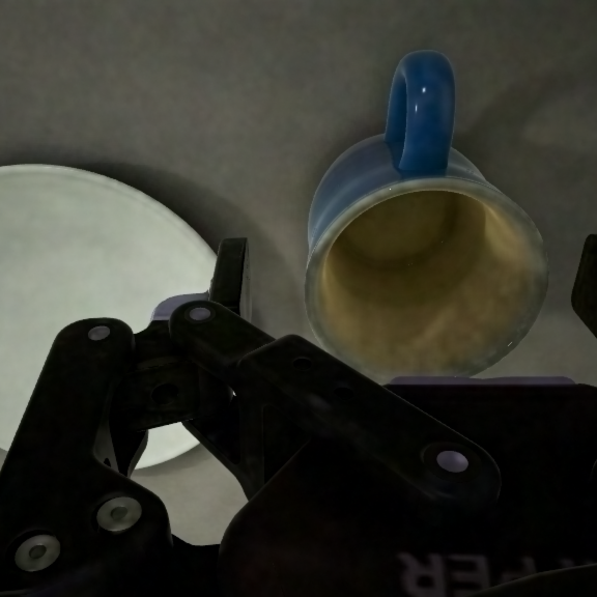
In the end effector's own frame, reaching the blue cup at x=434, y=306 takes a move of fifteen millimetres to the right, twenty-seven millimetres down and thirteen millimetres forward.
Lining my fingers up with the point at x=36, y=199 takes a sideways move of one hundred twenty-one millimetres to the left.
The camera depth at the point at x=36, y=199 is two hundred nine millimetres.
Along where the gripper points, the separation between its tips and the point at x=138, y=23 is fifty-one millimetres.
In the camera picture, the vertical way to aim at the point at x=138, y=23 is up.
